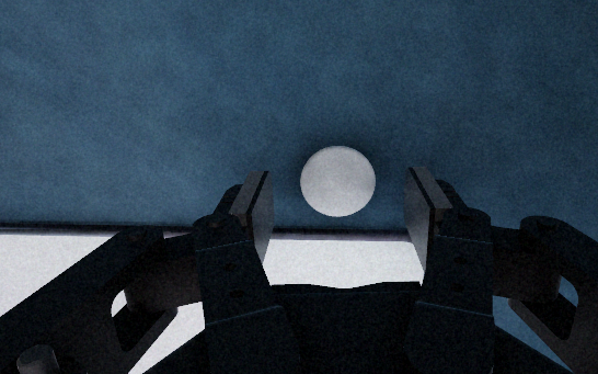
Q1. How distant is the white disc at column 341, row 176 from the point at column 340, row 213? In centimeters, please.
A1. roughly 1.7 cm

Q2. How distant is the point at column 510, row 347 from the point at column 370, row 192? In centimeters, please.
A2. roughly 9.9 cm

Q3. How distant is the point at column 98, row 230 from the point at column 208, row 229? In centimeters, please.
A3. roughly 9.4 cm

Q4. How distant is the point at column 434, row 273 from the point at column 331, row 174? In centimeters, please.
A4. roughly 8.5 cm

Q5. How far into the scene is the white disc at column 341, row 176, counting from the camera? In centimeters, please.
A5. roughly 15.9 cm

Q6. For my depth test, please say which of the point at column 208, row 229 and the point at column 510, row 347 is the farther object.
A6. the point at column 208, row 229

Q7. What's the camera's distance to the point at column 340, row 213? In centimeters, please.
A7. roughly 16.7 cm

